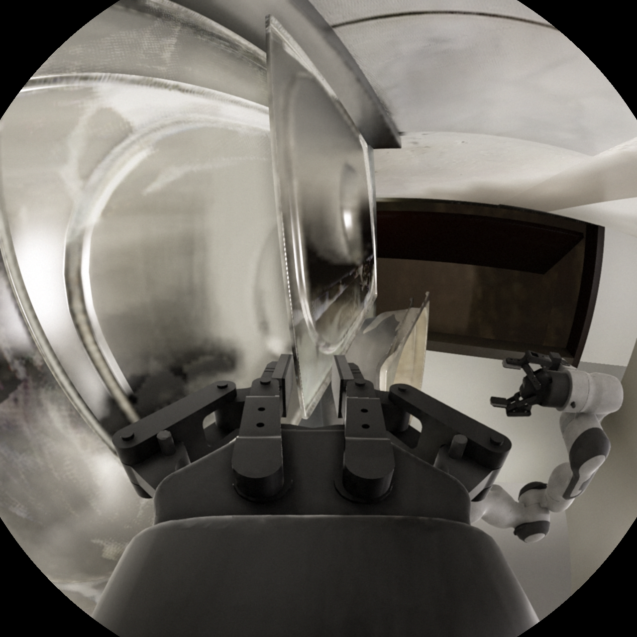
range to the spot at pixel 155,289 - 3.2 in
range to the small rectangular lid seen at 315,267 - 6.2 in
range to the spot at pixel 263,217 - 5.6 in
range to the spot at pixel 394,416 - 4.0 in
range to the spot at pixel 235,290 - 5.1 in
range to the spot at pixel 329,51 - 5.4 in
